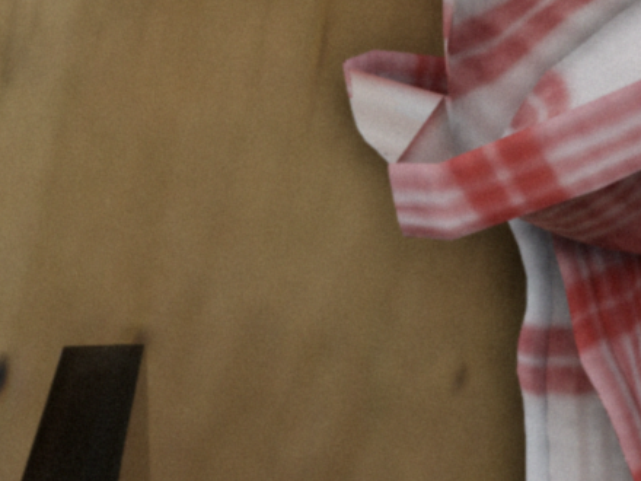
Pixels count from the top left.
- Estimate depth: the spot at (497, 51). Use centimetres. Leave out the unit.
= 20.1
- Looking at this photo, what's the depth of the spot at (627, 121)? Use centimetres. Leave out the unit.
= 18.0
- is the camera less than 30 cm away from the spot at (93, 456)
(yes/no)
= Yes.
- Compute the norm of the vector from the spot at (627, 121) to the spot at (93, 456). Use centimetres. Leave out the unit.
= 7.5
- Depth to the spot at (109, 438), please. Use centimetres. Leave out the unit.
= 13.4
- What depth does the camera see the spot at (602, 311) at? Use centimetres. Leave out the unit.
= 23.0
